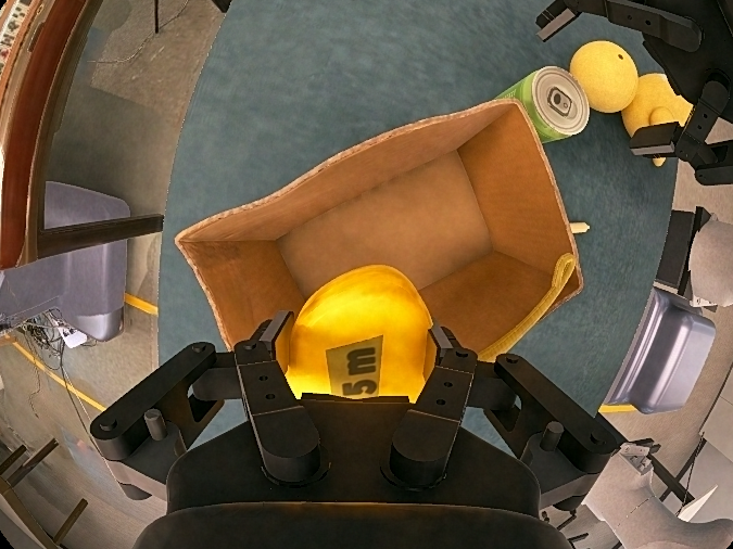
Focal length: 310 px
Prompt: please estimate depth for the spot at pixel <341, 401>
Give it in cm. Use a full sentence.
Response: The depth of the spot at pixel <341, 401> is 8.1 centimeters.

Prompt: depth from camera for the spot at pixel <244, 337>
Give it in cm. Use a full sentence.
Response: The distance between the lens and the spot at pixel <244, 337> is 20.5 centimeters.

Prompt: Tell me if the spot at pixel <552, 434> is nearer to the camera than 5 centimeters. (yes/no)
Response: no

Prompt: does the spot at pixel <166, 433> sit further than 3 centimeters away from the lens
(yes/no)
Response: yes

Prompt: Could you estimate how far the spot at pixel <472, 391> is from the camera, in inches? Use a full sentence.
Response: The range from the camera to the spot at pixel <472, 391> is 4.1 inches.

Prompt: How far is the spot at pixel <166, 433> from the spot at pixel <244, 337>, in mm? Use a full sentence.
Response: Between the spot at pixel <166, 433> and the spot at pixel <244, 337>, the distance is 145 millimeters.

